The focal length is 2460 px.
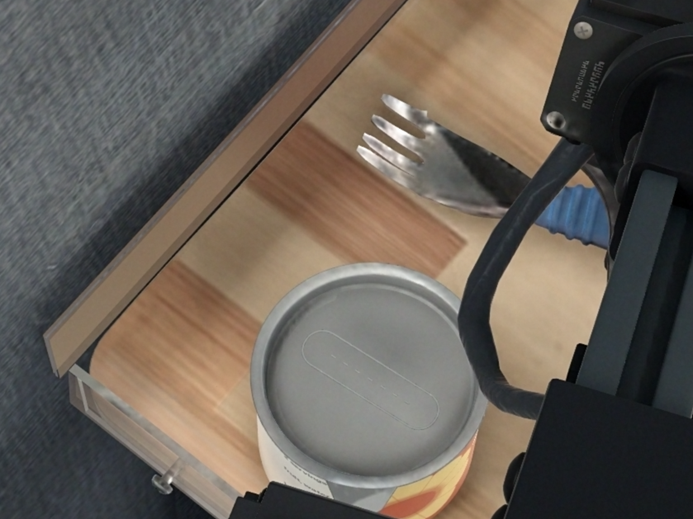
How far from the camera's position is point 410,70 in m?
0.779

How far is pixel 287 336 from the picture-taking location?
2.273 feet

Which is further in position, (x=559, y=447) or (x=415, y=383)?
(x=415, y=383)

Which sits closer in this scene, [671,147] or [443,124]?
[671,147]

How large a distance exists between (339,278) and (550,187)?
0.490 feet

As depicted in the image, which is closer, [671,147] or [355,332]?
[671,147]

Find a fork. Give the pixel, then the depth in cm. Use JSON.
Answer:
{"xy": [454, 179], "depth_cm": 73.4}

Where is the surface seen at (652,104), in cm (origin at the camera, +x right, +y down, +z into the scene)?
(6.1, -3.1, 48.6)

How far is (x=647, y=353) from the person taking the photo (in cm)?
42.8

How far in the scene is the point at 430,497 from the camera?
27.58 inches

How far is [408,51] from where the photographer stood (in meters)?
0.781

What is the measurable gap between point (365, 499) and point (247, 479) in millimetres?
68

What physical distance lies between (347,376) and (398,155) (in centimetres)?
8.2

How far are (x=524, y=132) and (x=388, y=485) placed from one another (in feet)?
0.493

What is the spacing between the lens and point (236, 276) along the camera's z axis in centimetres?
75.2

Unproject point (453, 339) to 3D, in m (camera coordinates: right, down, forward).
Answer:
(0.030, 0.023, 0.694)

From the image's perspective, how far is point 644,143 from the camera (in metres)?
0.471

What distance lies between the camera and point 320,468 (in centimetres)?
67.2
